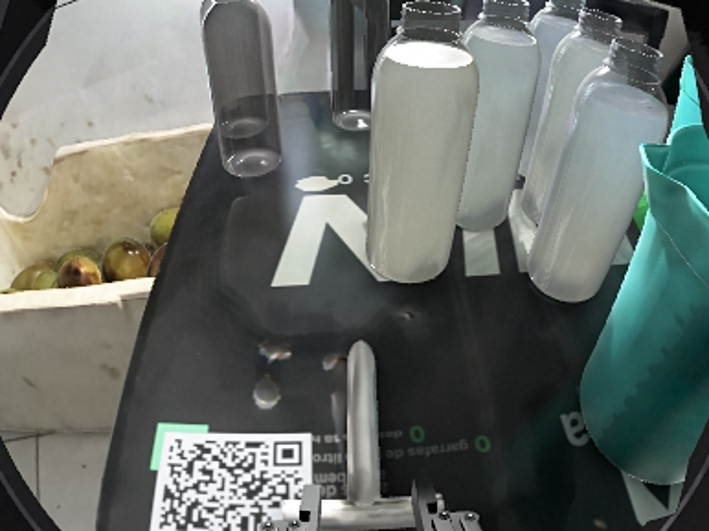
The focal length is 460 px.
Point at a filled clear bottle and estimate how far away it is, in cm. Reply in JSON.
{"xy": [408, 153], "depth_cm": 27.7}
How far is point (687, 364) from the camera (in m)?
0.16
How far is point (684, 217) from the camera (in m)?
0.15
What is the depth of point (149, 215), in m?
1.05
